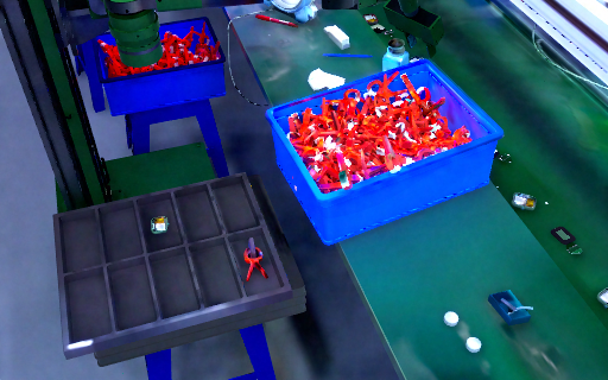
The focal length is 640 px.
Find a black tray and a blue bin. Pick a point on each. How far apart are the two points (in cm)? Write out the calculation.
Black tray: at (96, 266), depth ≈ 145.9 cm
Blue bin: at (473, 166), depth ≈ 133.9 cm
Offset in the image plane ≈ 85.9 cm
Depth offset = 145.9 − 133.9 = 12.0 cm
Total distance = √(offset in the image plane² + depth offset²) = √(85.9² + 12.0²) = 86.7 cm
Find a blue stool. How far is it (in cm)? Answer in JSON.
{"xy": [141, 125], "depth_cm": 222.6}
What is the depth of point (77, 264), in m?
1.490
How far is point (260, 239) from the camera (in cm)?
154.8
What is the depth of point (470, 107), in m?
1.368
